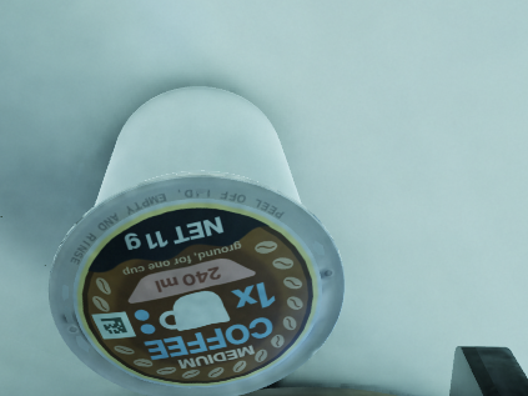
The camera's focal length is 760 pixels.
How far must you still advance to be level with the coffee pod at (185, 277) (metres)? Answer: About 0.008 m.
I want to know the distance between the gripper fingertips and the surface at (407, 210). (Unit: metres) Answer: About 0.079 m.
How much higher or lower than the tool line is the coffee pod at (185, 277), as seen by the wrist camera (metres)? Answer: Up 0.012 m.
